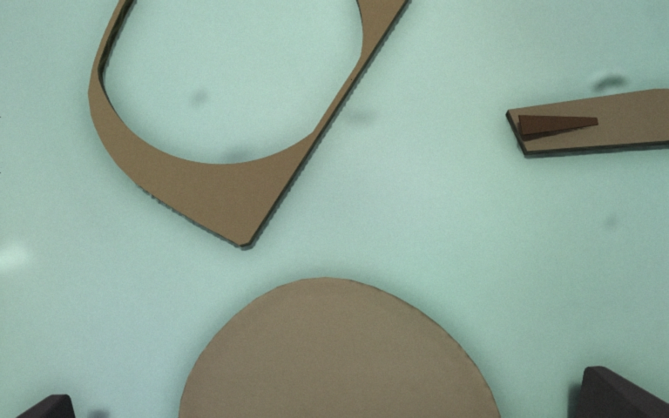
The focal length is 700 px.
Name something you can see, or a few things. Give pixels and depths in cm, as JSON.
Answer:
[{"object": "brown cardboard cutout", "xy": [219, 202], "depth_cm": 13.0}]

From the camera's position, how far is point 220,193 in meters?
0.13

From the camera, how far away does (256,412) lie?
11.9 centimetres

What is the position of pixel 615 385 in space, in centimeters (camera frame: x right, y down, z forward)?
(4.0, 2.5, 10.0)

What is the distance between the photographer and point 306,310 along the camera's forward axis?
0.12m

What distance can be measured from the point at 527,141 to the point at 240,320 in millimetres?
62

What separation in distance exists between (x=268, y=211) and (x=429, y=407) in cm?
4.5

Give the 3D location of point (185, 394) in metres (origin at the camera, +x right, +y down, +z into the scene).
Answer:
(-0.026, 0.032, 0.120)

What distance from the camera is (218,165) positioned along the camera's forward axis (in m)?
0.13

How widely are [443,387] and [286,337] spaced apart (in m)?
0.03

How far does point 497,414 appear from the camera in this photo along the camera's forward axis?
0.385 ft

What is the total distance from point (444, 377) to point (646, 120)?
0.06 meters

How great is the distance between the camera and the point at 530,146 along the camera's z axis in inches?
5.10

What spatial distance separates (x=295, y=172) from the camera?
132mm

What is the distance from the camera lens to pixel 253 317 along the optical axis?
0.12m
